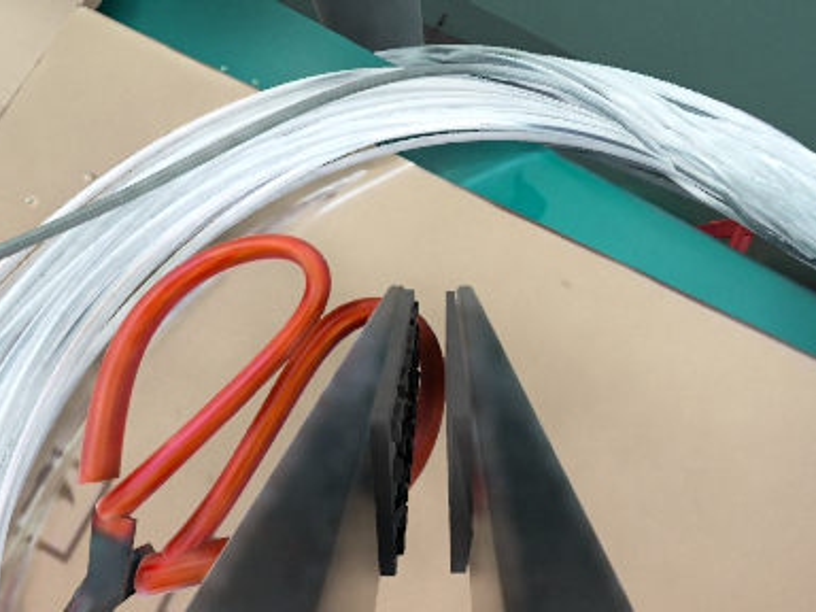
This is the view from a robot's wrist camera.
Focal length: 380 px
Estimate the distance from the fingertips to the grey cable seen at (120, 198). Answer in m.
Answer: 0.10 m
